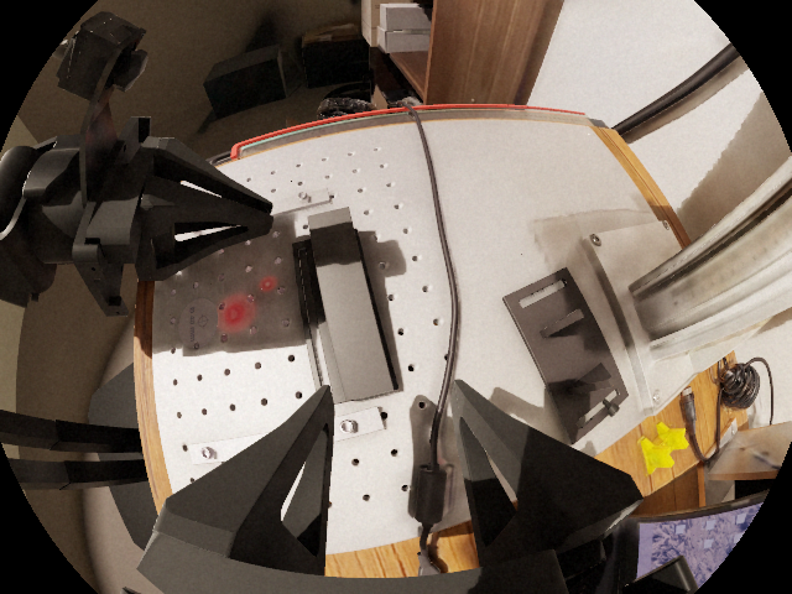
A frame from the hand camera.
Operator: so is the silver strip near (317, 198) left of the tool tip or what
(A) No (B) Yes
Robot: B
Operator: For alignment with the black angle bracket near (339, 291), how should the TCP move across and up or down in its own frame?
(A) right 29 mm, up 9 mm (B) left 29 mm, up 9 mm
Robot: B
Operator: How far must the jaws travel forward to reach the level of the black angle bracket near (339, 291)?
(A) 116 mm (B) 80 mm (C) 55 mm
Robot: B
Operator: Compute the distance along the gripper's forward axis from the finger tips to the black finned fixture plate near (579, 340).
(A) 42 mm (B) 67 mm
Robot: B
Operator: how far the silver column near (668, 296) from gripper fingers
(A) 219 mm (B) 419 mm
Robot: A
Operator: Find the gripper displacement, left-right and up-down in the camera view, that aligns it with pixel (118, 291).
(A) left 155 mm, down 36 mm (B) left 155 mm, up 36 mm (C) right 155 mm, down 36 mm (D) right 155 mm, up 36 mm
Robot: B
Operator: how much to nudge the hand left or right for the black finned fixture plate near (579, 340)
(A) left 144 mm (B) right 144 mm
Robot: B
